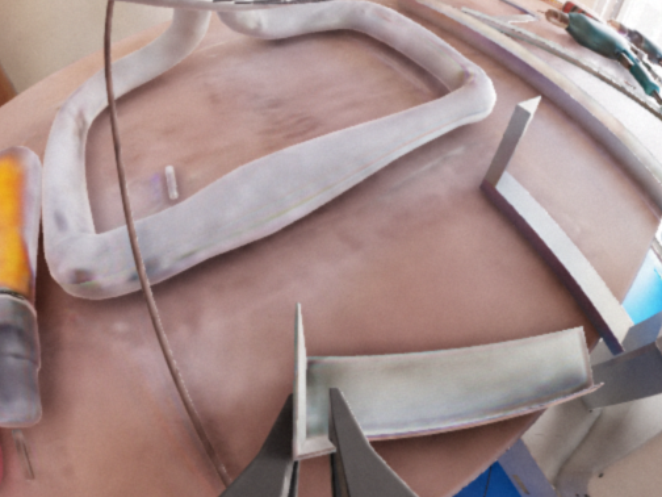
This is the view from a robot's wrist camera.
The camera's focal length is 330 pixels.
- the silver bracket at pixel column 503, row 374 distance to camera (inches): 5.5
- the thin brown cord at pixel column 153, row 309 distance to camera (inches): 5.0
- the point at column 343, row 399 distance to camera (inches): 3.5
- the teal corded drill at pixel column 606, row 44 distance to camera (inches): 14.5
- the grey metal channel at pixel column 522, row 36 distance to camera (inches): 14.4
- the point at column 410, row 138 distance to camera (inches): 7.8
